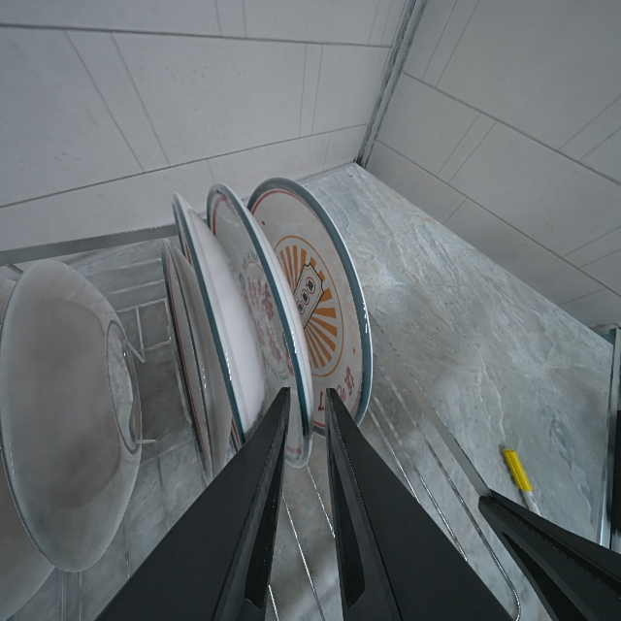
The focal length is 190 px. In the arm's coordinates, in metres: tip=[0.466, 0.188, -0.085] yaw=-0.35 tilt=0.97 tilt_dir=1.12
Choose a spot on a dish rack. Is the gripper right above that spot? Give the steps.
Dish rack: pixel (38, 249)
Where the gripper would land: (305, 396)
Error right in the picture: about -0.225 m
Error up in the picture: about 0.112 m
Picture right, in the arm's axes = (cos(yaw), sin(yaw)) = (cos(-0.35), sin(-0.35)) = (0.939, -0.343)
Picture up, in the arm's axes = (-sin(yaw), cos(yaw)) = (0.343, 0.939)
Move = error right * picture right + error up * picture up = -0.225 * (0.939, -0.343) + 0.112 * (0.343, 0.939) = (-0.173, 0.182) m
Goal = tip + move = (0.466, 0.188) + (-0.173, 0.182) = (0.293, 0.370) m
Length of the move = sqrt((-0.173)^2 + 0.182^2) = 0.251 m
Lined up (within 0.02 m)? 0.251 >= 0.02, so no
